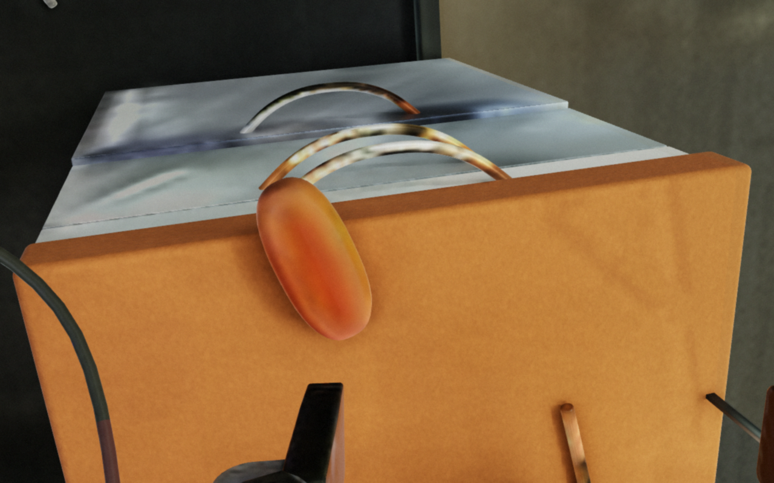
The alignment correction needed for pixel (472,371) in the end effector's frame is 0.8 centimetres right and 10.4 centimetres down.
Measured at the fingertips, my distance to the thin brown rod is 30.5 centimetres.
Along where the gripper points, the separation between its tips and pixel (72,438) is 18.1 centimetres.
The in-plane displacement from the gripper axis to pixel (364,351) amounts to 5.1 centimetres left and 8.4 centimetres down.
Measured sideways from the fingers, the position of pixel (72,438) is 19.4 centimetres left.
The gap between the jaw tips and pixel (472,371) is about 25.9 centimetres.
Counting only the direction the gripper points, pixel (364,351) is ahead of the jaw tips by 21.9 centimetres.
